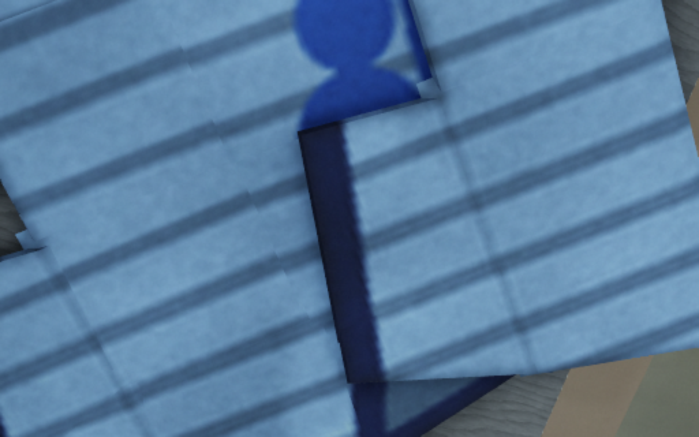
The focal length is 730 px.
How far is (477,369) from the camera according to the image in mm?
277

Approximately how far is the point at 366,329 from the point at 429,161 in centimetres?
6.6

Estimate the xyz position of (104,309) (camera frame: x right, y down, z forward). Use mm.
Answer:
(-88, 33, 262)

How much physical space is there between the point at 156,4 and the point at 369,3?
0.069m

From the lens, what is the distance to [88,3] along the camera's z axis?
232 millimetres

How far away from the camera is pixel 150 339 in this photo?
0.266 meters

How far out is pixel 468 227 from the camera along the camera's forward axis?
0.260 metres

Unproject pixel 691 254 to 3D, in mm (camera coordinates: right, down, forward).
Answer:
(127, 13, 271)

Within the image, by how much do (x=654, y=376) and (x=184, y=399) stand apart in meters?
1.373

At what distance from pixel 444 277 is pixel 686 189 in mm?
93

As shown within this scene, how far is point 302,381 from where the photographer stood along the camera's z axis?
27.6 cm

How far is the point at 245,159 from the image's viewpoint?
0.251 m

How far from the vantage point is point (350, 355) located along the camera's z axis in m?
0.270

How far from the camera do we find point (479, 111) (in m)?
0.248

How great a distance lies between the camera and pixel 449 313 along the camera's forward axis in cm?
26.9

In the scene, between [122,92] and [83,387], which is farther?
[83,387]

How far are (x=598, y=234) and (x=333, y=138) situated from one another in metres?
0.103

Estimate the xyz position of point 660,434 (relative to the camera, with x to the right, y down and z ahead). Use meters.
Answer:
(0.635, 0.443, 1.488)

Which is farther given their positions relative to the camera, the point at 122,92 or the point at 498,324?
the point at 498,324

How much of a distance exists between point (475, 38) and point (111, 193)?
5.28 inches

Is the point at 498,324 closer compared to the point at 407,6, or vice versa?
the point at 407,6
